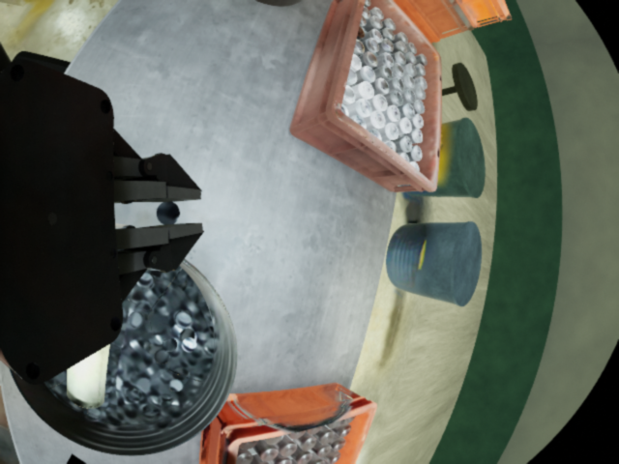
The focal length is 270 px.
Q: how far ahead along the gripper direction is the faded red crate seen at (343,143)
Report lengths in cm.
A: 31.2
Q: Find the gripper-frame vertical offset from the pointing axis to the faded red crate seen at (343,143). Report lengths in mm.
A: up 114
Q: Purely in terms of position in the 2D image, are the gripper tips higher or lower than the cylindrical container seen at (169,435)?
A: higher
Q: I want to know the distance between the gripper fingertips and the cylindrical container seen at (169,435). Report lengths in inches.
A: 8.9
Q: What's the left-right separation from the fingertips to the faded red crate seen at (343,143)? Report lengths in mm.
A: right 110
